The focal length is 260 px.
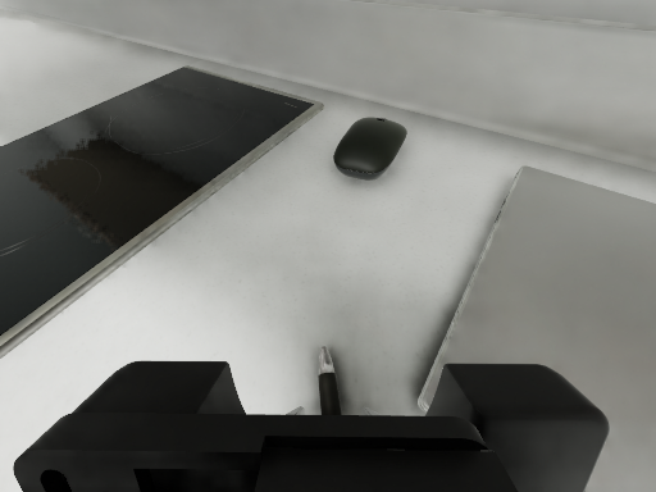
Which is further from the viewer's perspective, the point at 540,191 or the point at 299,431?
the point at 540,191

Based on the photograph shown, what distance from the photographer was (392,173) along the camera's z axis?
273 mm

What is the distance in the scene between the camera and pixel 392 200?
249 millimetres

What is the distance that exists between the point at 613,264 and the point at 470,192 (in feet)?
0.371

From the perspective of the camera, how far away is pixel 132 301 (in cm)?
19.8

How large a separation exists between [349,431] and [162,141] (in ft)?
1.249

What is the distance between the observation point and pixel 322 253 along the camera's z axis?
0.710 feet

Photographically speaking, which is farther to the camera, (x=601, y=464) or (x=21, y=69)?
(x=21, y=69)

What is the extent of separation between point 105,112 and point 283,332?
16.71 inches

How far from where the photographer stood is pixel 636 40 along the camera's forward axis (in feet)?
0.700

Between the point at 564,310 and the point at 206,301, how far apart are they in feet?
0.778

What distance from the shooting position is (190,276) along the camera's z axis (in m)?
0.209

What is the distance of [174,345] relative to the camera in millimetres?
177

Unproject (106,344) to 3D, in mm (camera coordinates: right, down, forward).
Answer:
(-153, 68, 179)

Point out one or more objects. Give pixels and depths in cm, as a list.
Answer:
- black computer mouse (369, 150): 25.0 cm

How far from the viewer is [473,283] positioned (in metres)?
0.171

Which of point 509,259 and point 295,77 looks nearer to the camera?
point 509,259

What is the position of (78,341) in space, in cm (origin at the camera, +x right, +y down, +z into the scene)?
(-17.4, 6.7, 18.1)
